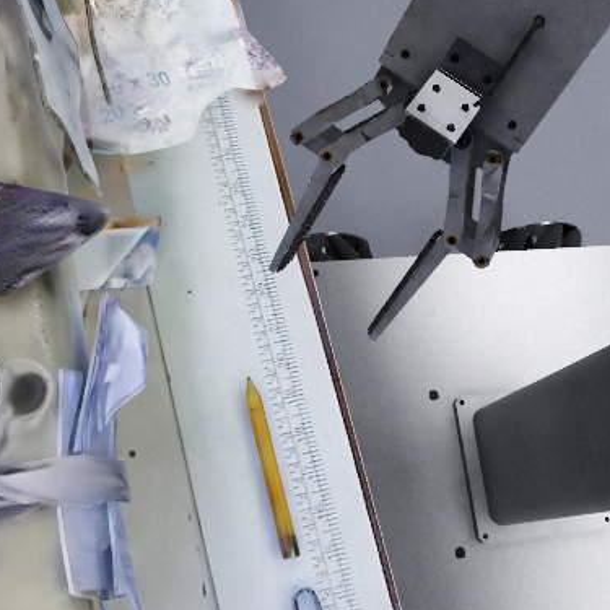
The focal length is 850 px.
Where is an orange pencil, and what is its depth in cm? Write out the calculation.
Position in the image: (287, 531)
Edge pixels: (247, 380), (292, 559)
Apparent size = √((292 - 247)² + (559 - 380)²) = 185 px
True size ≈ 11.6 cm
Distance = focal length × true size / apparent size = 850 × 11.6 / 185 = 53.3 cm
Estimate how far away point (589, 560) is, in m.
1.02
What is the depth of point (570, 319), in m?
1.11
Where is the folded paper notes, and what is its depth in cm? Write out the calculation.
Position in the image: (113, 386)
Edge pixels: (89, 365), (147, 376)
Apparent size = √((147 - 89)² + (376 - 365)²) = 59 px
True size ≈ 2.3 cm
Distance = focal length × true size / apparent size = 850 × 2.3 / 59 = 33.1 cm
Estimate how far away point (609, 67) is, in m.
1.66
